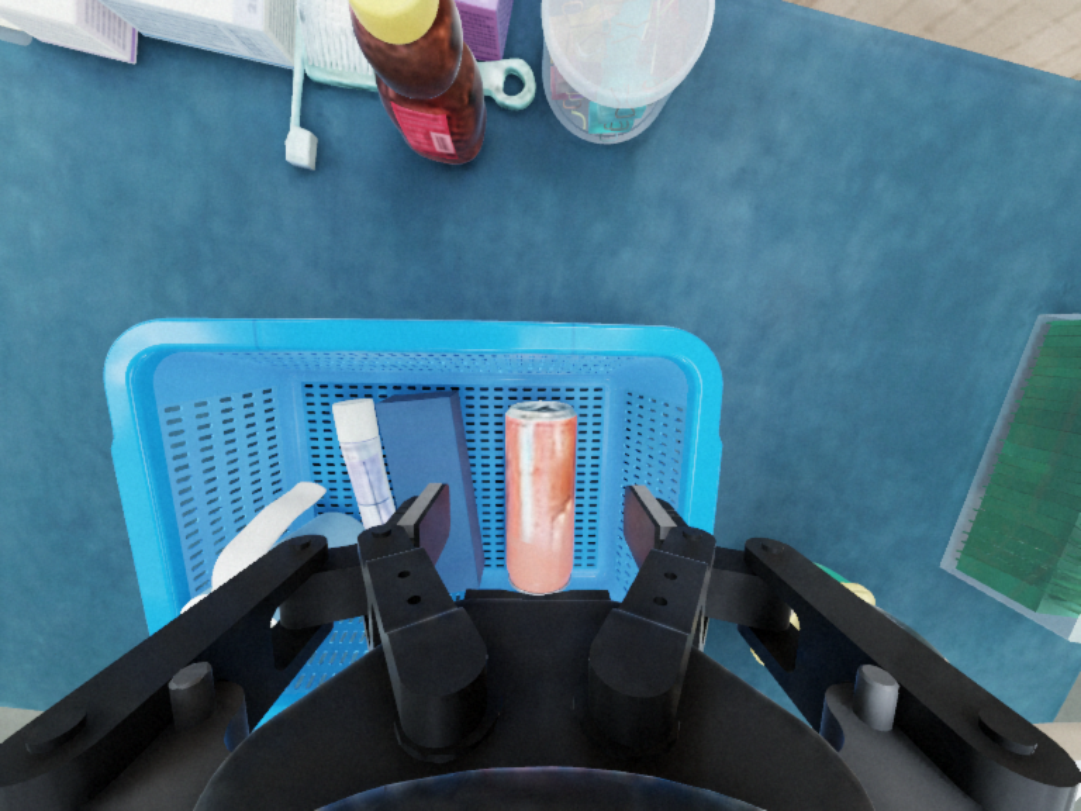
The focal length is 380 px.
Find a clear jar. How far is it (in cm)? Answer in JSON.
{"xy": [584, 111], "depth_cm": 25.8}
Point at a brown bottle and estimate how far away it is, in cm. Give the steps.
Pixel: (441, 106)
Opposite edges: (378, 94), (474, 59)
Span in the image = √((474 − 378)² + (94 − 59)²) = 102 px
Real span ≈ 6.0 cm
Depth = focal length × real span ÷ span in the image = 380 × 6.0 ÷ 102 = 22.4 cm
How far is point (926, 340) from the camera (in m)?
0.332
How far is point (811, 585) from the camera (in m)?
0.083
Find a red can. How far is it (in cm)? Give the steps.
Pixel: (548, 539)
Opposite edges: (505, 498), (573, 498)
Span in the image = 573 − 505 = 68 px
Real span ≈ 5.3 cm
Depth = focal length × real span ÷ span in the image = 380 × 5.3 ÷ 68 = 29.6 cm
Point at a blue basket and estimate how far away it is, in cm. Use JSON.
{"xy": [437, 359], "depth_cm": 25.2}
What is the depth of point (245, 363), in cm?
26.3
